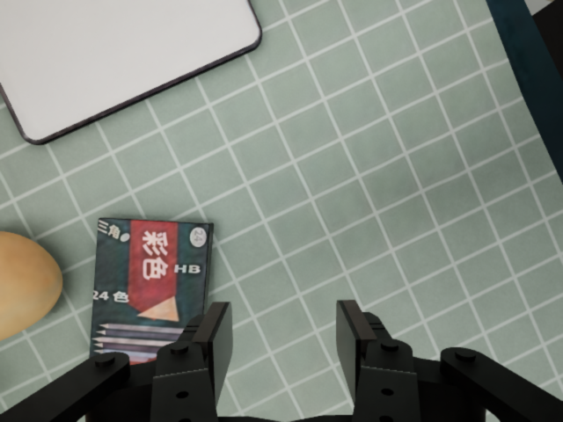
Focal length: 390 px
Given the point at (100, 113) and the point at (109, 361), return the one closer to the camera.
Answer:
the point at (109, 361)
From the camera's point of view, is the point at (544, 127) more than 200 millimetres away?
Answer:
yes
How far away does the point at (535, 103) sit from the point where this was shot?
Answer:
about 343 millimetres
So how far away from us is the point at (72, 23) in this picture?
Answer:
about 325 millimetres
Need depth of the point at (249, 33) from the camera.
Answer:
about 329 millimetres
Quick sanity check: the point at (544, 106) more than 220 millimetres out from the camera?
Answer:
yes
